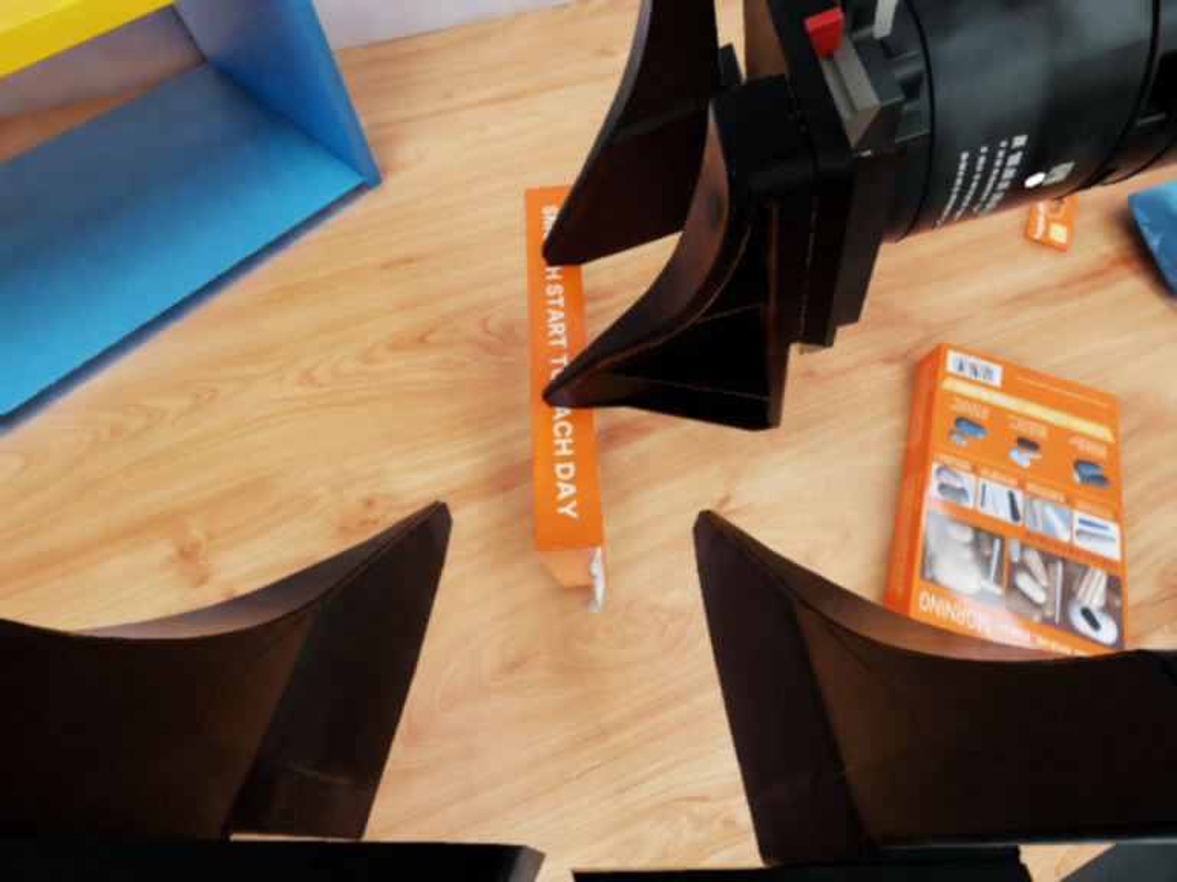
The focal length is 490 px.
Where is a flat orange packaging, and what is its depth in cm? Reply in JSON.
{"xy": [1042, 222], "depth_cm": 37.0}
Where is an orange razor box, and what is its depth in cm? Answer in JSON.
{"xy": [573, 483], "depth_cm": 17.5}
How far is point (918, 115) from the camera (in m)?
0.085
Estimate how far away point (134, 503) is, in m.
0.272
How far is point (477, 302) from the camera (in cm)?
33.1
